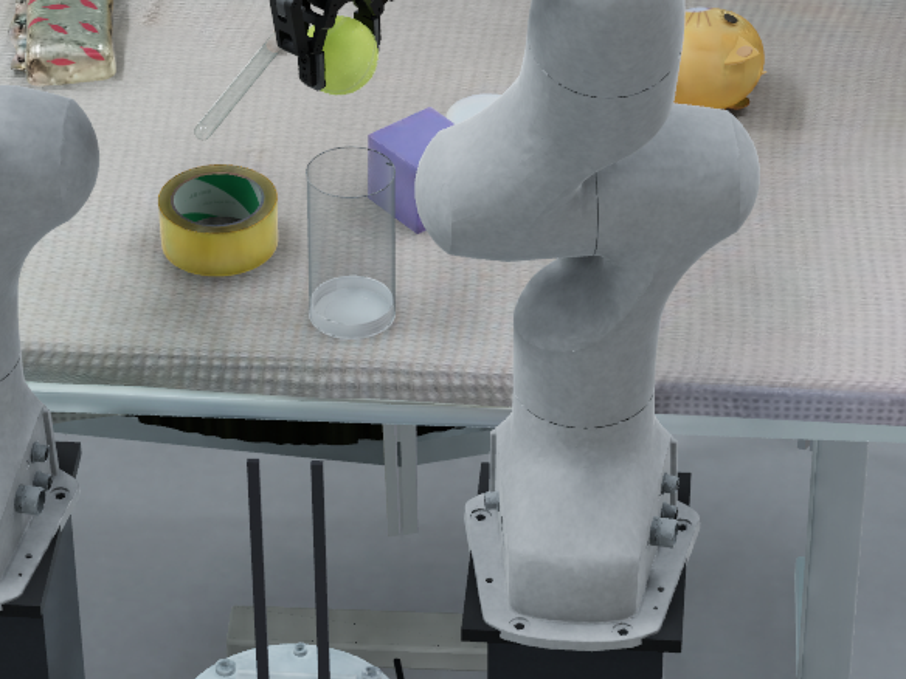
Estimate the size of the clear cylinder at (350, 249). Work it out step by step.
True size ≈ 16.5 cm
Edge pixels: (350, 145), (350, 339)
Apparent size = 339 - 145 = 194 px
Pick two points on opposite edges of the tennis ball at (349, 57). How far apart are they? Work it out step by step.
True size ≈ 6.3 cm
Edge pixels: (347, 94), (353, 18)
Apparent size = sqrt((353 - 347)^2 + (94 - 18)^2) = 76 px
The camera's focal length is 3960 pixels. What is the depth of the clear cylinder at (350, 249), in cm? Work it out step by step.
Depth = focal length * true size / apparent size = 3960 * 16.5 / 194 = 336.8 cm
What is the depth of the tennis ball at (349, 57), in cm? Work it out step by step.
Depth = focal length * true size / apparent size = 3960 * 6.3 / 76 = 328.3 cm
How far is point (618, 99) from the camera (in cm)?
276.5
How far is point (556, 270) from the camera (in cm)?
302.8
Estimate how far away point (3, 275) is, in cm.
302.6
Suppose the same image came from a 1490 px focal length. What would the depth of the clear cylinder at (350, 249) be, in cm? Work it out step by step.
Depth = focal length * true size / apparent size = 1490 * 16.5 / 194 = 126.7 cm
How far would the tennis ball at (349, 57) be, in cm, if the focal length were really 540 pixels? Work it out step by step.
Depth = focal length * true size / apparent size = 540 * 6.3 / 76 = 44.8 cm
